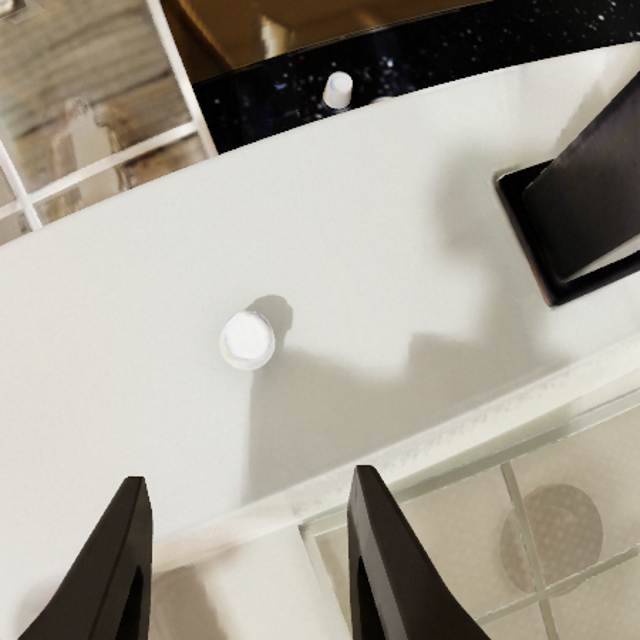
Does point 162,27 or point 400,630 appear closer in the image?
point 400,630

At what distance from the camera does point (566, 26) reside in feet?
1.24

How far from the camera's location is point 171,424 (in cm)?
17.3

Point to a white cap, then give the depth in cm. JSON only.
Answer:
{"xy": [252, 347], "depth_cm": 16.1}

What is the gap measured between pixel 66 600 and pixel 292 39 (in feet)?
1.08

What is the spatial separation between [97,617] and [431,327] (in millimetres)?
132

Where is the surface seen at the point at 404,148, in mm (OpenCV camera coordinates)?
(26, -51, 192)

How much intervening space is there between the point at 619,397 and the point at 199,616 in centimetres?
21.9

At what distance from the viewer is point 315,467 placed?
176 mm

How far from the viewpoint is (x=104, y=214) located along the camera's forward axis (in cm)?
17.9

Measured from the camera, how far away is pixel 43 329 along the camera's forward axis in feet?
0.56

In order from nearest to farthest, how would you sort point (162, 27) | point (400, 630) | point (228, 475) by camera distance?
point (400, 630) → point (228, 475) → point (162, 27)

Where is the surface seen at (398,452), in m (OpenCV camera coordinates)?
(0.025, 0.041, 0.202)

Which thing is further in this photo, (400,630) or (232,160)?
(232,160)

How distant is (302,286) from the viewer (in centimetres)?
18.3

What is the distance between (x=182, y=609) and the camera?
25.6 centimetres

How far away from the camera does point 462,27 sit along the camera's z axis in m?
0.37
